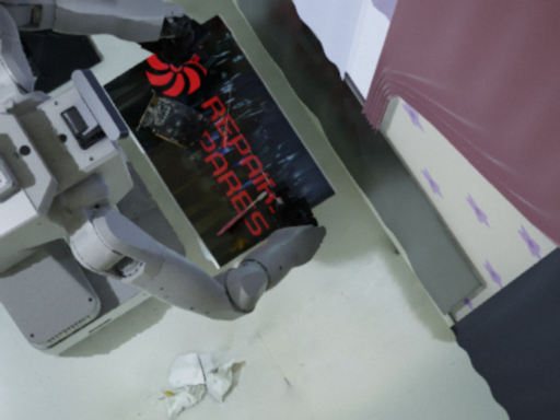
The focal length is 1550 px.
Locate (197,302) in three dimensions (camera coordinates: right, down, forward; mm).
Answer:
(-192, 215, 3600)

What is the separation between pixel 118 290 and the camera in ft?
13.991

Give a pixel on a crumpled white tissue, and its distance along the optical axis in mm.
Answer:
(224, 382), 4444 mm

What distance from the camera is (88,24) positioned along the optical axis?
153.59 inches

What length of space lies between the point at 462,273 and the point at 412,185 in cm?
26.1

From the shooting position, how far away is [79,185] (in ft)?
11.184

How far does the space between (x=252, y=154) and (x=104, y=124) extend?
1064 millimetres

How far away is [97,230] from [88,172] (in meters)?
0.130

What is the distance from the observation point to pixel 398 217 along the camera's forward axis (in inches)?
166.47

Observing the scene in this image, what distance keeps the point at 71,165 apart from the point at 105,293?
37.54 inches

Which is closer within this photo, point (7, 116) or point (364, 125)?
point (7, 116)

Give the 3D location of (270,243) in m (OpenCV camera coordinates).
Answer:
(-0.024, 0.084, 3.917)

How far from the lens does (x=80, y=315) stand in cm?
414.1

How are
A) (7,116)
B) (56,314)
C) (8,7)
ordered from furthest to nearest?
(56,314) → (8,7) → (7,116)

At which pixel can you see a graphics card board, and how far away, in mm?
(159,117), 4353 mm

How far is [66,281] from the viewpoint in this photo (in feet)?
13.445

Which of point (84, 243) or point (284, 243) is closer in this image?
point (84, 243)

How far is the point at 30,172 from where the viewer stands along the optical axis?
10.772 ft

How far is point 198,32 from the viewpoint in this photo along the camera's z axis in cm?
412.1
